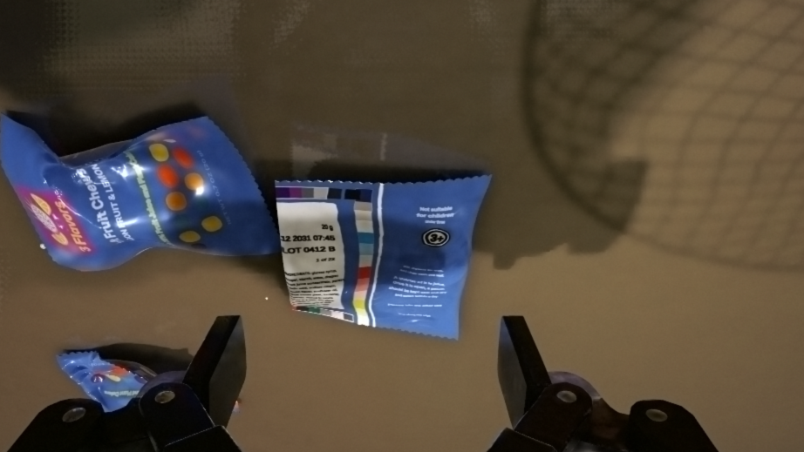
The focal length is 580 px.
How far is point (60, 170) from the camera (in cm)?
18.4
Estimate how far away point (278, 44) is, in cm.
16.6
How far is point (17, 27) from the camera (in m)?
0.165
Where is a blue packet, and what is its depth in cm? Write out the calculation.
Location: (411, 242)
Edge pixels: (283, 263), (469, 257)
Span in pixels = √((469 − 283)² + (263 − 257)²) = 186 px
True span ≈ 6.6 cm
Distance = focal length × true span / span in pixels = 580 × 6.6 / 186 = 20.6 cm
